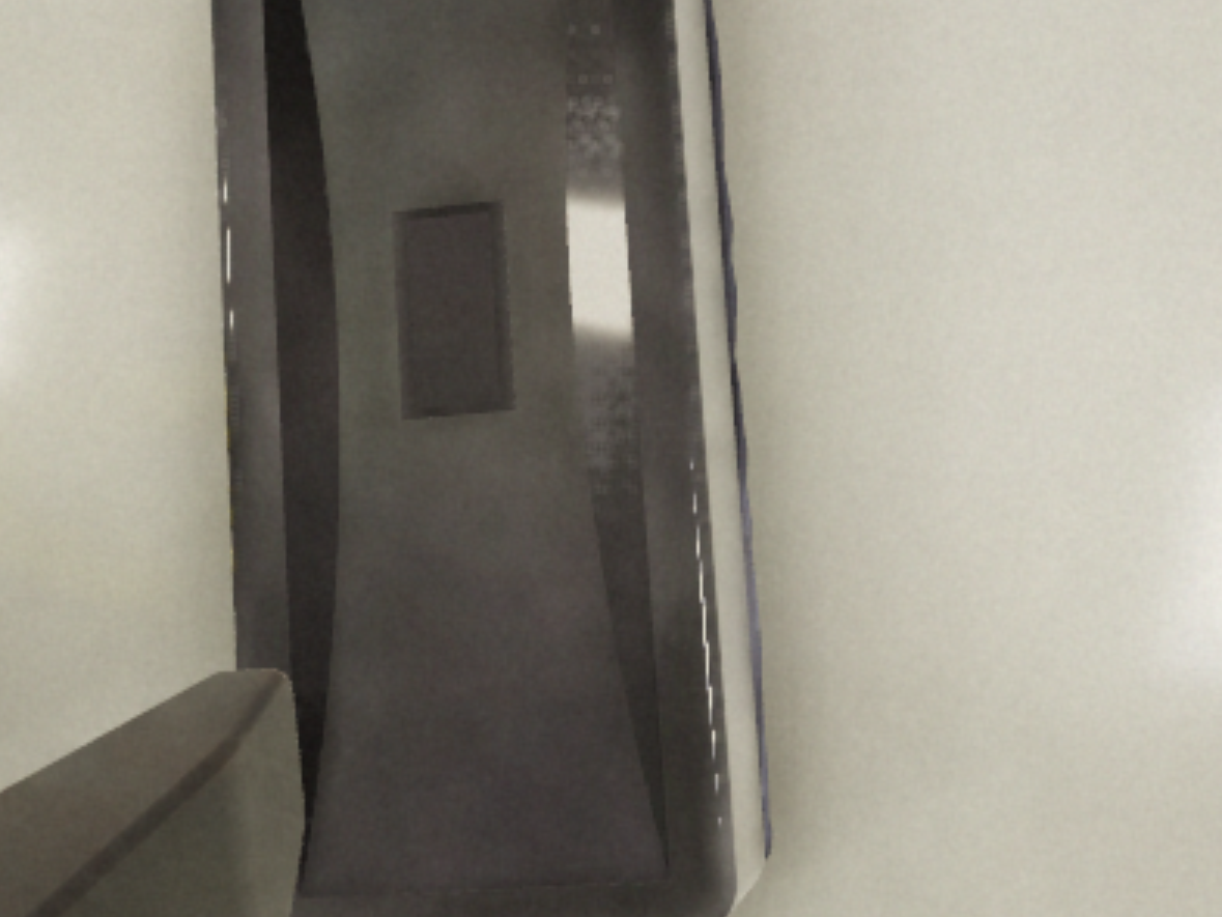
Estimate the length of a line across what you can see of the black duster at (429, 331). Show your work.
Real size ≈ 5.4 cm
Edges: (224, 345), (736, 311)
Apparent size = sqrt((736 - 224)^2 + (345 - 311)^2) = 513 px
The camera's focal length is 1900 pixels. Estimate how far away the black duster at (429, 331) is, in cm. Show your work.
Depth = focal length * real size / apparent size = 1900 * 5.4 / 513 = 20.0 cm
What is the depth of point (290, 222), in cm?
19.0
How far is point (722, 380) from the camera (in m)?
0.20
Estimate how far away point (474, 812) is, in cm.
18.0
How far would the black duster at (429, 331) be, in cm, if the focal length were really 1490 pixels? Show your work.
Depth = focal length * real size / apparent size = 1490 * 5.4 / 513 = 15.7 cm
